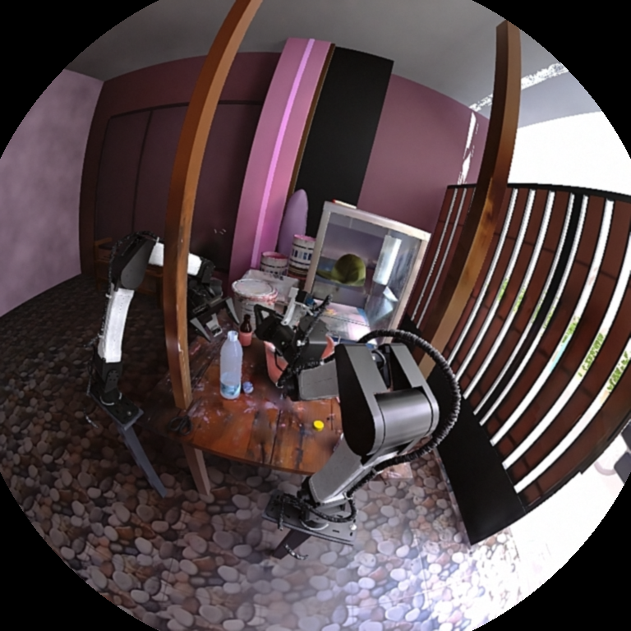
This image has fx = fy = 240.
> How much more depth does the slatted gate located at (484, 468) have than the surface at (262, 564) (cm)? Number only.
28
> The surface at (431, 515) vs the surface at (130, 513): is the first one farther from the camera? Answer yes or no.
yes
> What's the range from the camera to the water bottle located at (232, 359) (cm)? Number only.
61
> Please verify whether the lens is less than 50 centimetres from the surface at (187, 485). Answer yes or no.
no
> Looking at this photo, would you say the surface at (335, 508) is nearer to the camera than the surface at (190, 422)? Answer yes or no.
yes
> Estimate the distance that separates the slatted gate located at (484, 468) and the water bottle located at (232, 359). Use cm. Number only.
140
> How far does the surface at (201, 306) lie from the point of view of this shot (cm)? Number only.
63
